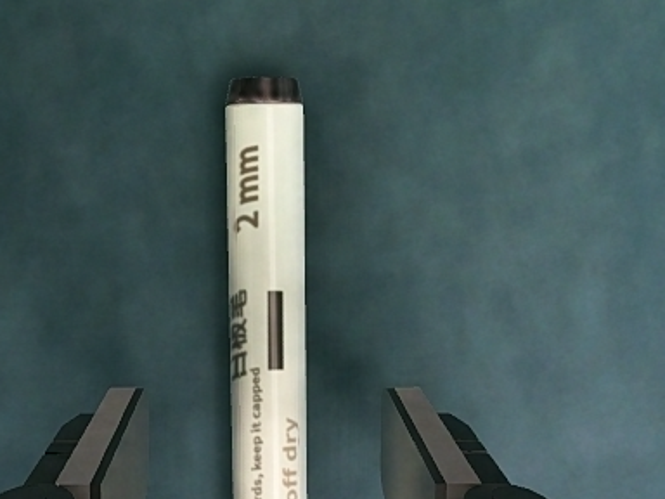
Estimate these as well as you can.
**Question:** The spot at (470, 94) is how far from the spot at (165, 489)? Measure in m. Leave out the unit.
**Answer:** 0.112

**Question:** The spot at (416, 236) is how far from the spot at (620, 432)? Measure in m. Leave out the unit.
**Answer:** 0.065

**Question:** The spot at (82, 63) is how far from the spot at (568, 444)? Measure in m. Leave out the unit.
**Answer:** 0.138

